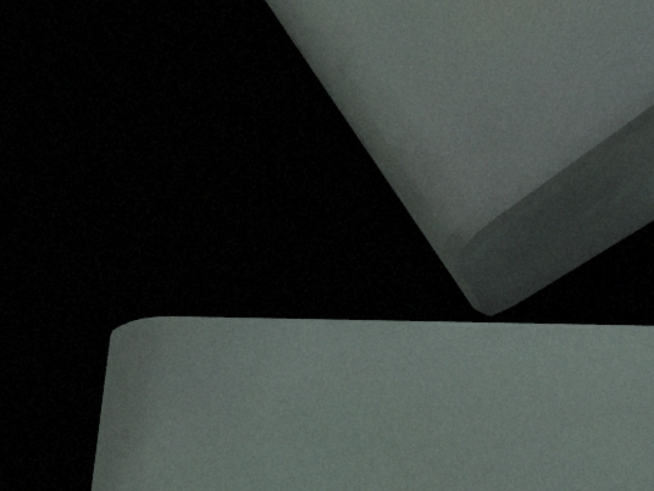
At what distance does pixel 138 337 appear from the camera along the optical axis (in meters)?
0.106

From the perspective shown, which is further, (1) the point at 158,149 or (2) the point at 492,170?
(1) the point at 158,149

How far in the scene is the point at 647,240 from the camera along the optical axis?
13.5 centimetres

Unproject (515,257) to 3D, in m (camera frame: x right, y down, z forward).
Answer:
(0.017, 0.001, 0.118)

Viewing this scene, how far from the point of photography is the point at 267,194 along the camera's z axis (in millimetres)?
142

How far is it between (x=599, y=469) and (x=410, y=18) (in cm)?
4.3

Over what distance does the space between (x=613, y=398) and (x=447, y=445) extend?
1.3 centimetres

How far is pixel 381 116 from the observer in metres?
0.114

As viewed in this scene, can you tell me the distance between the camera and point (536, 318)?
133 millimetres

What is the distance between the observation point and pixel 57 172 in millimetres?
146

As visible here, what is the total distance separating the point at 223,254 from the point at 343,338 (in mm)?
39

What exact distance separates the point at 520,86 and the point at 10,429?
6.4 centimetres

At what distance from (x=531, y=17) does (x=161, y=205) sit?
0.166 feet

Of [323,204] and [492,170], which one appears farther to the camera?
[323,204]

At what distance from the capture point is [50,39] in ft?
0.499

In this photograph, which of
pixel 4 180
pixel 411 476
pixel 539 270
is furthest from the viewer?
pixel 4 180

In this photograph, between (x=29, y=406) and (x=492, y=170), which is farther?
(x=29, y=406)

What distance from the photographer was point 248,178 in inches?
5.62

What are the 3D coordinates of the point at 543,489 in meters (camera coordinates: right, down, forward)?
(0.016, 0.019, 0.097)

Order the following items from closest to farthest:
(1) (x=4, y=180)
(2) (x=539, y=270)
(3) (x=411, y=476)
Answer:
(3) (x=411, y=476), (2) (x=539, y=270), (1) (x=4, y=180)

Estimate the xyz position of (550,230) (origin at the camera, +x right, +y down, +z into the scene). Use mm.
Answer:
(20, -1, 117)

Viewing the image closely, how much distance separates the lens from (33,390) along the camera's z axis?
137mm
